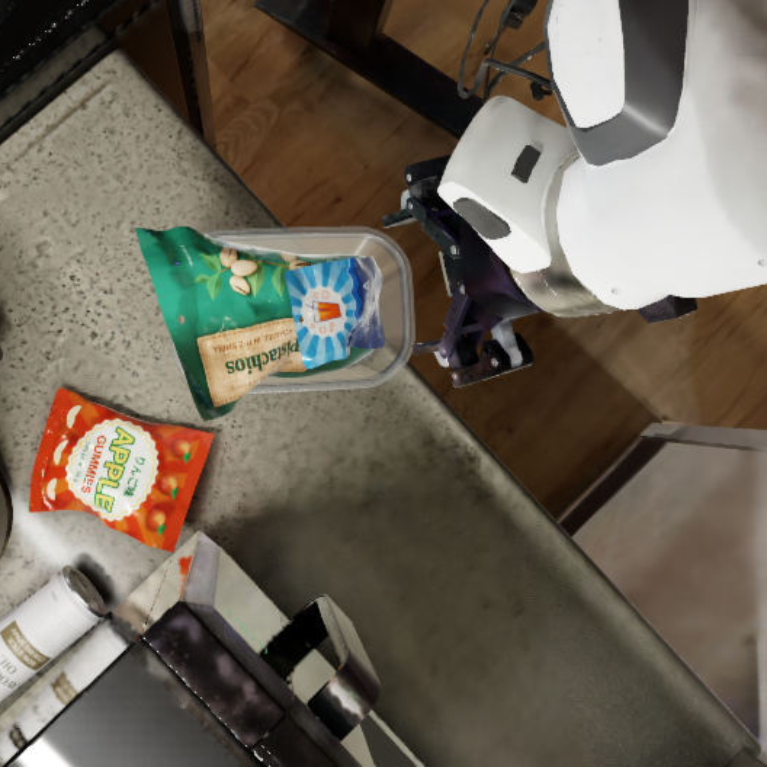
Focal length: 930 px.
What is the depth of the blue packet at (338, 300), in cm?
74.4
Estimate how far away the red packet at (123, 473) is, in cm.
76.7
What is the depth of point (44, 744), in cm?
51.1
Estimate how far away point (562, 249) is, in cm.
46.2
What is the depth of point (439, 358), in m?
0.643
